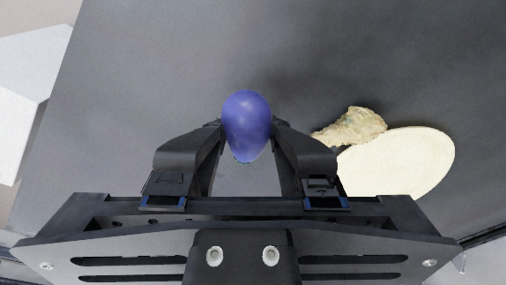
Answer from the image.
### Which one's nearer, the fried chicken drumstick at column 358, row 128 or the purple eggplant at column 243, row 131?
purple eggplant

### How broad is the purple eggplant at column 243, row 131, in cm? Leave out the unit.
3.6

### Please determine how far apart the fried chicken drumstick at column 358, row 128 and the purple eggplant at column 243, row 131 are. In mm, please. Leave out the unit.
142

